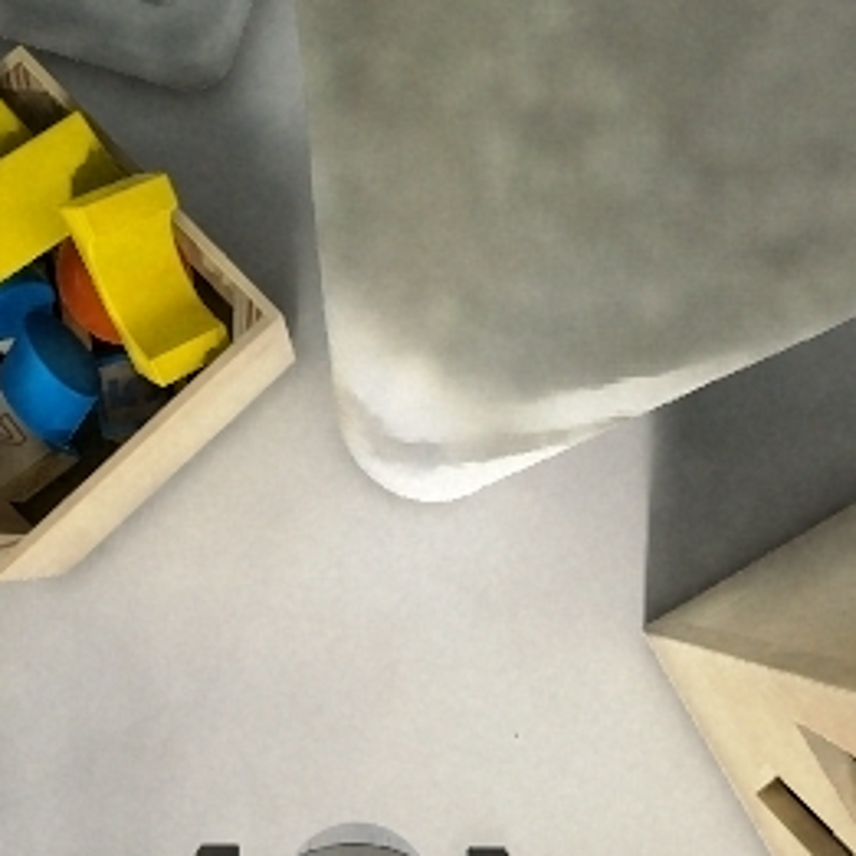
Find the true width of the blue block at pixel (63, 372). 0.036m
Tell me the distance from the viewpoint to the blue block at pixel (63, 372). 0.248m
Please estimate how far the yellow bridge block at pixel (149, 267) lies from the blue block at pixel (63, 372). 0.047m
